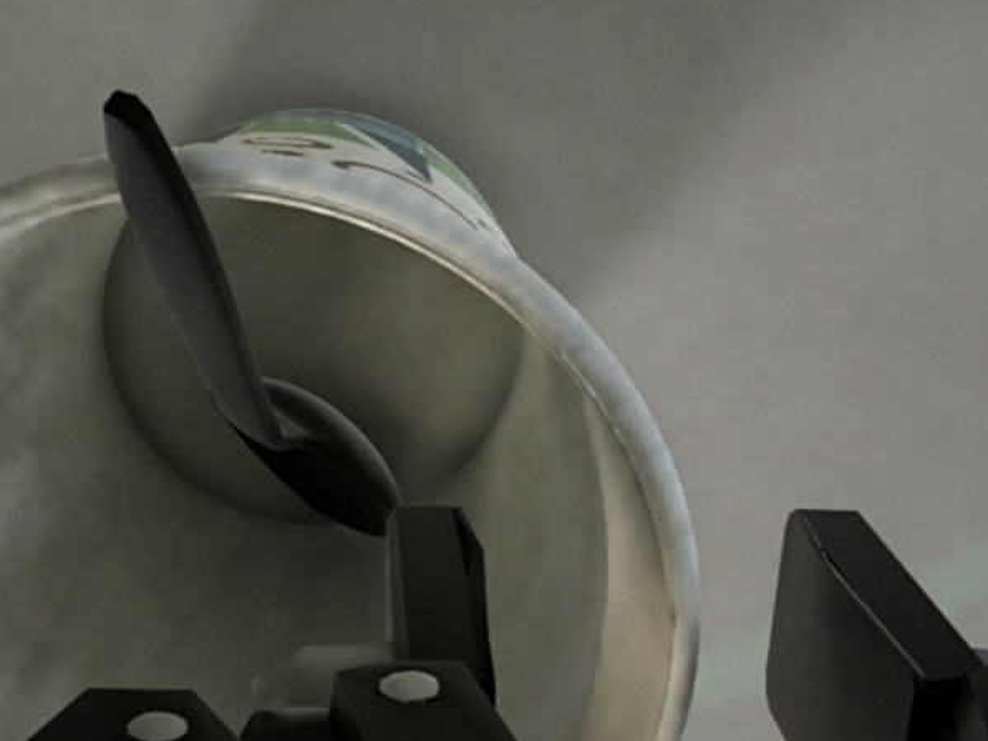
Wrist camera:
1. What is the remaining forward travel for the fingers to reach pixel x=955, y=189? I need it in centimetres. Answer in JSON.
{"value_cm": 8.5}
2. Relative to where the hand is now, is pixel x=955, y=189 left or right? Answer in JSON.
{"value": "right"}
